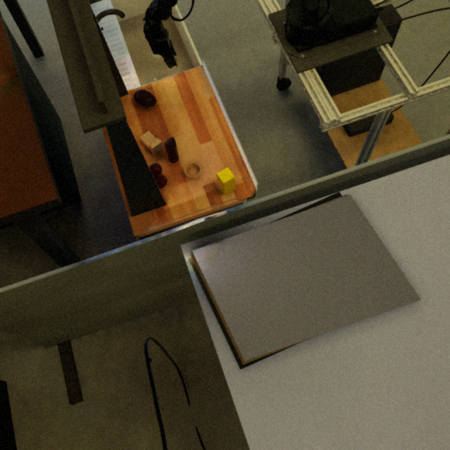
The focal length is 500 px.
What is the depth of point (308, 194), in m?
0.953
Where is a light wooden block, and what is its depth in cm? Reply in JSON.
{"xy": [158, 146], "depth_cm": 117.4}
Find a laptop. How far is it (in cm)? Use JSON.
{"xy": [318, 248], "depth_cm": 85.7}
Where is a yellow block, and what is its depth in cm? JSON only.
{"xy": [223, 182], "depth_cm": 106.8}
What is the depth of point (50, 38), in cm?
213.5
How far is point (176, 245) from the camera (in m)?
1.015
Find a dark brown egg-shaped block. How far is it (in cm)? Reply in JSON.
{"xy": [145, 96], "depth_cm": 121.8}
